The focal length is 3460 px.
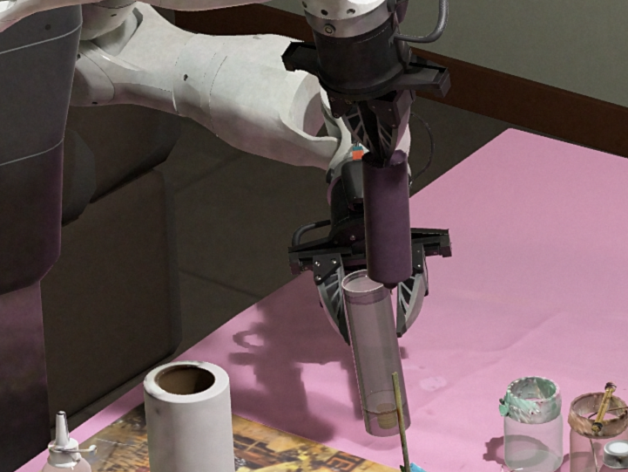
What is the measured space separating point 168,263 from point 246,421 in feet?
5.18

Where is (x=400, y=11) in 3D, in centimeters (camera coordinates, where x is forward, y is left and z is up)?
(289.4, -7.2, 18.8)

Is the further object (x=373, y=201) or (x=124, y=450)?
(x=124, y=450)

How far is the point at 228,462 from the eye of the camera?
2.87 m

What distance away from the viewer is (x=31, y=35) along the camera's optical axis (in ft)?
10.01

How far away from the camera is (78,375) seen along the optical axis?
4.66m

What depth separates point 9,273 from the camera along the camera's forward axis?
315.5cm

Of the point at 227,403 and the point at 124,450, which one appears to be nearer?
the point at 227,403

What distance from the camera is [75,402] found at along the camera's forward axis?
4671mm

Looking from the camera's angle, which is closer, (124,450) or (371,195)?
(371,195)

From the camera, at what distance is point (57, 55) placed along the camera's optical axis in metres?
3.08

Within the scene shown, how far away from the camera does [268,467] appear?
311.3 centimetres

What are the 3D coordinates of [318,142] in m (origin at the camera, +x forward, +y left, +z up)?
(3.232, -0.004, 0.087)

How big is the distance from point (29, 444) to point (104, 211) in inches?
54.22

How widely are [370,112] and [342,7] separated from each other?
0.530 feet

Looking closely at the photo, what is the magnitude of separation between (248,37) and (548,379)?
47.7 centimetres

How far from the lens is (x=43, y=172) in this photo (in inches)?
123.07
